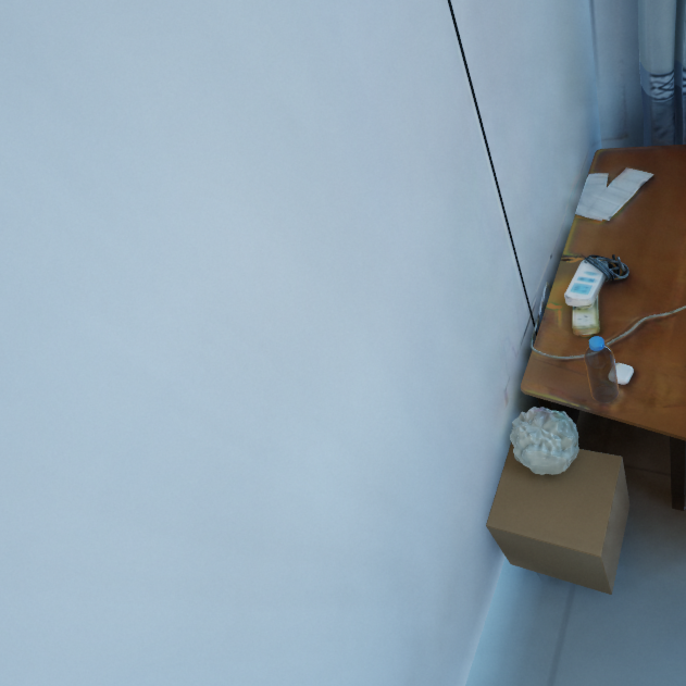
### Between the clear bottle at pixel (601, 378) and the spot at (640, 261), which is nearer the lens?
the clear bottle at pixel (601, 378)

### Between the crumpled whitish ball at pixel (545, 428) and the white paper sheets at pixel (608, 198), which is nearer the lens?
the crumpled whitish ball

### Between the spot at (236, 371) and the spot at (171, 164), which is nearer the lens?
the spot at (171, 164)

### Between the spot at (514, 386) and the spot at (287, 186), which is nearer the lens?
the spot at (287, 186)

### Between the spot at (520, 44) and the spot at (140, 445), which is nearer the lens?
the spot at (140, 445)

